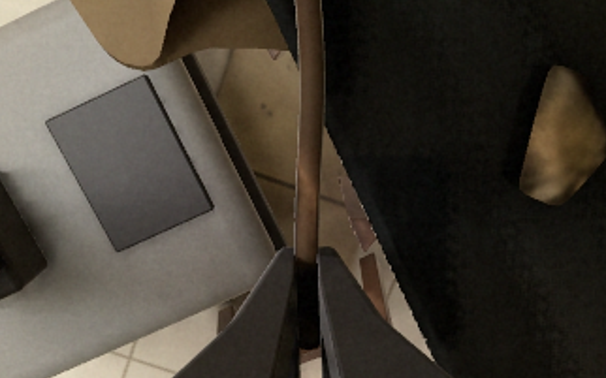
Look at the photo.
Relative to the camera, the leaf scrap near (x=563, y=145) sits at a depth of 10.9 centimetres.
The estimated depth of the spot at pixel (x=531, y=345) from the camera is 12.5 centimetres.
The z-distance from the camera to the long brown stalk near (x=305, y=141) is 10.2 centimetres.
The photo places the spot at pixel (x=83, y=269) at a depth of 83.5 centimetres.
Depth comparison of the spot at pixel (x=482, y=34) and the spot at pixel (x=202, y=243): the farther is the spot at pixel (x=202, y=243).
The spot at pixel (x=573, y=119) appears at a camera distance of 10.7 centimetres.
